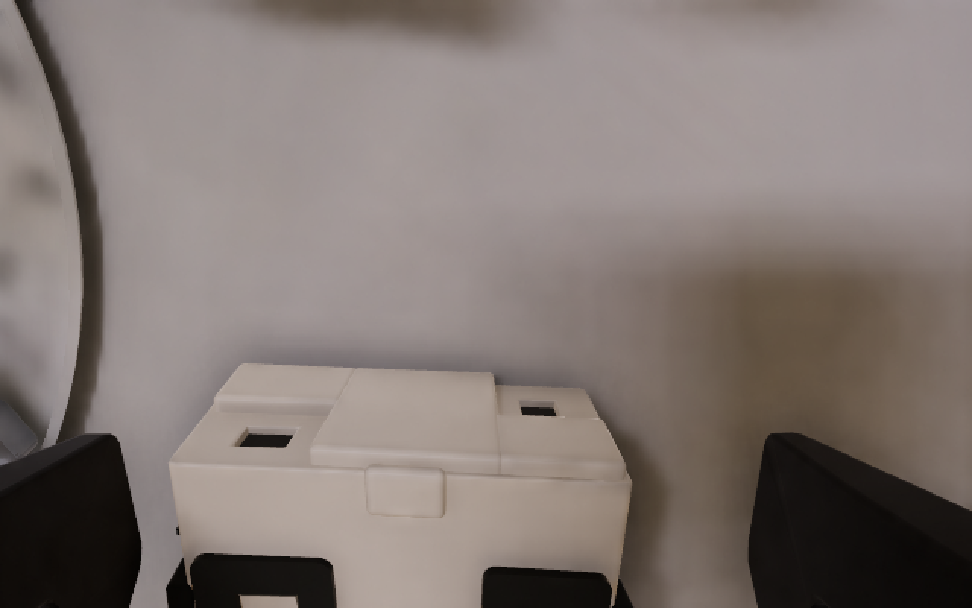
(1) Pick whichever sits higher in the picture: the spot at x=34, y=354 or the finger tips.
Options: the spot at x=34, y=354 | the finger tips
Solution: the spot at x=34, y=354
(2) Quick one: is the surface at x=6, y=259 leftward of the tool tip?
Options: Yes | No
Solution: Yes
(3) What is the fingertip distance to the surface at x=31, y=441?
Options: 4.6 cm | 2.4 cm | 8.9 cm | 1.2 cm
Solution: 4.6 cm
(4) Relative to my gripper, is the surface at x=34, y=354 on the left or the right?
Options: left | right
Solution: left
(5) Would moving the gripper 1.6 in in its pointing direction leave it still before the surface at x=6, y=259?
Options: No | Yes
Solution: No
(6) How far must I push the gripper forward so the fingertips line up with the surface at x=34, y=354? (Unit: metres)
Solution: 0.016 m
